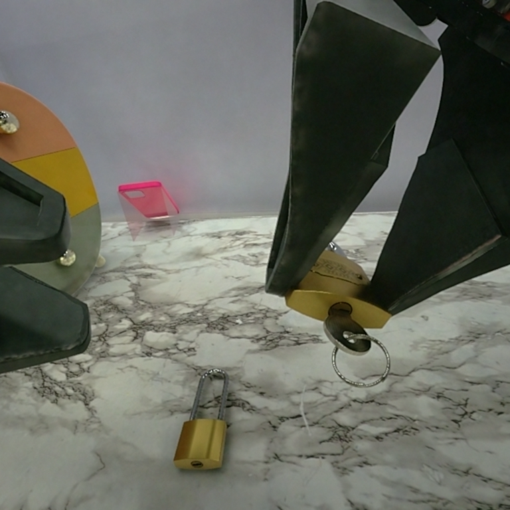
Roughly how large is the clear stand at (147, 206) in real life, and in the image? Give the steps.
Actual span ≈ 9.4 cm
Edge pixels: (145, 187), (152, 239)
Span in the image = √((152 - 145)² + (239 - 187)²) = 52 px
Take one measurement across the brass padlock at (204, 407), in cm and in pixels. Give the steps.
Actual span ≈ 7.1 cm
Edge pixels: (196, 469), (210, 369)
Span in the image = √((210 - 196)² + (469 - 369)²) = 101 px
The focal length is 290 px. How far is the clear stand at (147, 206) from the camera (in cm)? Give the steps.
Distance from the camera = focal length × actual span / span in the image = 290 × 9.4 / 52 = 52.4 cm
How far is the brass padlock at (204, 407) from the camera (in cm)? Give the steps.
Distance from the camera = focal length × actual span / span in the image = 290 × 7.1 / 101 = 20.4 cm
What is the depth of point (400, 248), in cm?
10.6
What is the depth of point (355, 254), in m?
0.408
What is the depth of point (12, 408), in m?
0.244
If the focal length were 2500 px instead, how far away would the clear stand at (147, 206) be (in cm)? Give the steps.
Distance from the camera = focal length × actual span / span in the image = 2500 × 9.4 / 52 = 451.9 cm
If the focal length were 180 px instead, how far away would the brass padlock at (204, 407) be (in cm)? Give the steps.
Distance from the camera = focal length × actual span / span in the image = 180 × 7.1 / 101 = 12.7 cm
